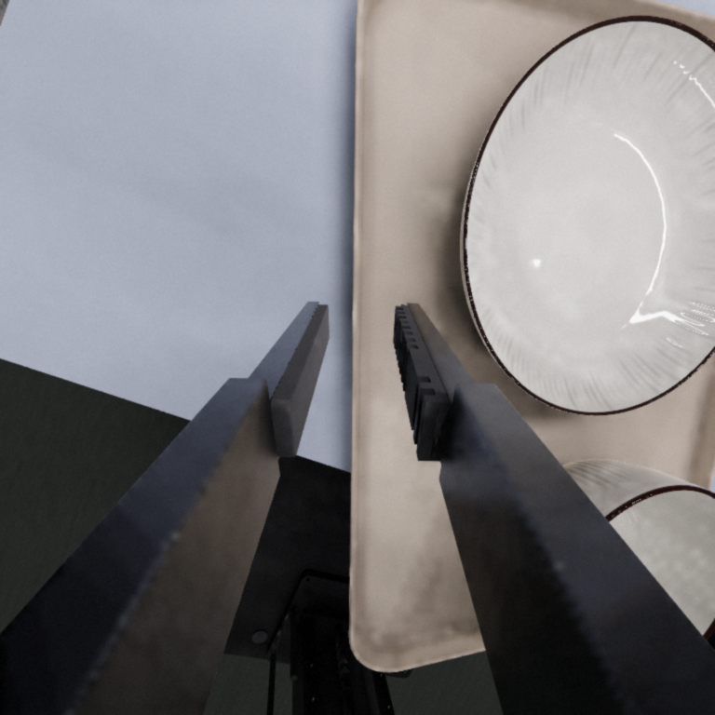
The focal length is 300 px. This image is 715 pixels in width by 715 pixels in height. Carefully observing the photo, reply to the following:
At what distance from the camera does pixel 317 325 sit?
0.077m

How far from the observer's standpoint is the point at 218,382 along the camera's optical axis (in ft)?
0.498

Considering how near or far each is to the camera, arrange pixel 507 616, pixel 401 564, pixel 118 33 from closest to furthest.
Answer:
pixel 507 616 < pixel 118 33 < pixel 401 564

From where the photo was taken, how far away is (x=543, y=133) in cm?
14.8

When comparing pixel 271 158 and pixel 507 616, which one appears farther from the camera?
pixel 271 158

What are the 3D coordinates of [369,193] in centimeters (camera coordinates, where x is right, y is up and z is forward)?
(0.6, 8.0, 14.8)

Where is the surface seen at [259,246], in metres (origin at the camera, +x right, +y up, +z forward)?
(-0.047, 0.053, 0.145)

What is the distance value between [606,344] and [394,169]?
0.158 metres

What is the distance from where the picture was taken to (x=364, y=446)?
17.1 cm

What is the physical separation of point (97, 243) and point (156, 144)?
0.163 feet

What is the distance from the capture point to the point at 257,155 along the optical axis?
138 mm

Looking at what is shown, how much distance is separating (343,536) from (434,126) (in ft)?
2.051

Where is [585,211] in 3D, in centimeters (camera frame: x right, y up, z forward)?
(12.4, 7.9, 16.5)

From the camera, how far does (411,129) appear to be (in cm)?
14.7

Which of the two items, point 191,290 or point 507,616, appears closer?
point 507,616

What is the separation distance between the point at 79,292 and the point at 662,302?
1.012ft

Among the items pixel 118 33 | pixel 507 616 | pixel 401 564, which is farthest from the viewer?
pixel 401 564

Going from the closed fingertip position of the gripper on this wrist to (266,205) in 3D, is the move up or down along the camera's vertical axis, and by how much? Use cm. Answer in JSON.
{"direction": "up", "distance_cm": 6.0}

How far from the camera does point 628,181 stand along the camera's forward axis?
6.57 inches

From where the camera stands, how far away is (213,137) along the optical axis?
134 mm

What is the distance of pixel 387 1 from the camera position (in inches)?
5.33

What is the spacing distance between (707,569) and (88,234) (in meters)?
0.351

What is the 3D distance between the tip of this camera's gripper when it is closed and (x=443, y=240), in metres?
0.091

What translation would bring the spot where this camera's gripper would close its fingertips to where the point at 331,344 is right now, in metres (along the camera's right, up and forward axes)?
(-0.015, -0.005, 0.063)

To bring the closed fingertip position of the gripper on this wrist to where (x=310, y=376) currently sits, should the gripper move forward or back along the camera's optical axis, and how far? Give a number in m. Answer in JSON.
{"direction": "back", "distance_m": 0.033}

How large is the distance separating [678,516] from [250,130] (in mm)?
302

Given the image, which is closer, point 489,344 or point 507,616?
point 507,616
